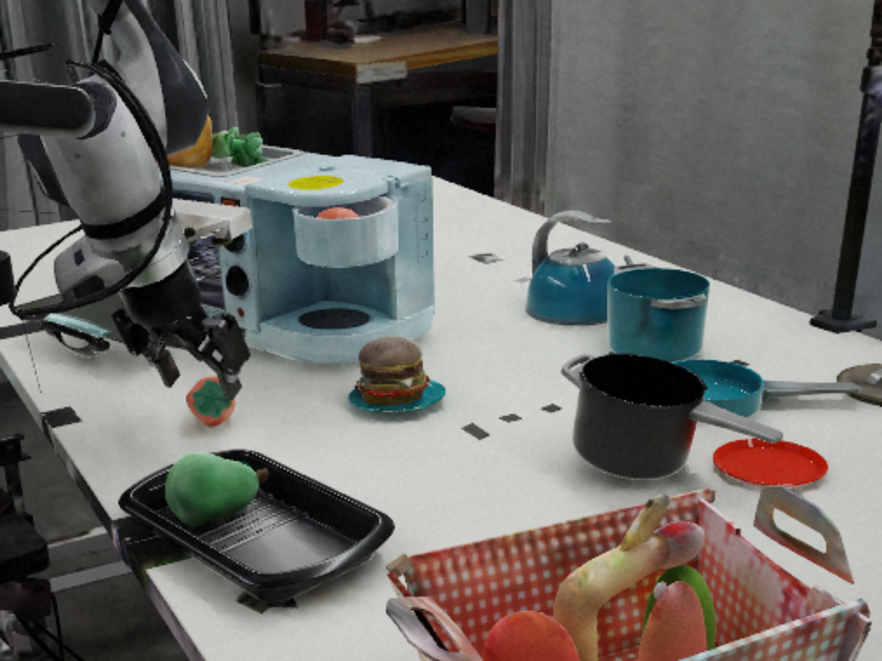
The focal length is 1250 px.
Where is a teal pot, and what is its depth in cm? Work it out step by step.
Position in the image: (654, 310)
Opposite edges: (607, 306), (706, 317)
Apparent size = √((706 - 607)² + (317 - 306)²) = 100 px
Real size ≈ 10.9 cm
Distance from the camera = focal length × real size / apparent size = 1250 × 10.9 / 100 = 136.2 cm
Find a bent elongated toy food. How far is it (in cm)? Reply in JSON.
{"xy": [677, 547], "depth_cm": 82.8}
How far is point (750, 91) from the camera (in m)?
1.946
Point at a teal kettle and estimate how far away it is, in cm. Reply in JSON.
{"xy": [588, 286], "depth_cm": 153.5}
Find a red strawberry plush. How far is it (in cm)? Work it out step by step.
Position in the image: (207, 402)
Opposite edges: (196, 384), (225, 420)
Apparent size = √((225 - 196)² + (420 - 384)²) = 46 px
Real size ≈ 4.8 cm
Distance from the camera = focal length × real size / apparent size = 1250 × 4.8 / 46 = 130.4 cm
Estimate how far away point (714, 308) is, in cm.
158.0
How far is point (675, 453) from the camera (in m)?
1.134
